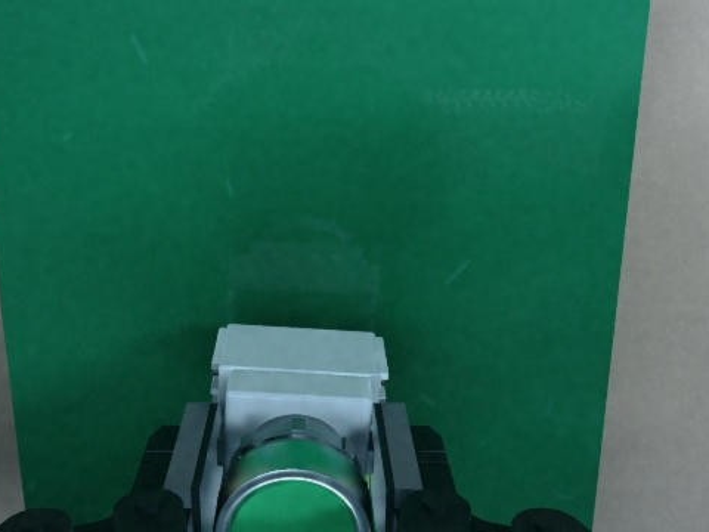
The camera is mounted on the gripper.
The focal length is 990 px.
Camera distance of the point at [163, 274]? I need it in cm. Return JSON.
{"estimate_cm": 24.2}
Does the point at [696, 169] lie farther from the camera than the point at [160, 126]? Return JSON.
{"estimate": true}
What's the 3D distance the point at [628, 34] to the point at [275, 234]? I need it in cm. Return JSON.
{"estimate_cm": 9.2}
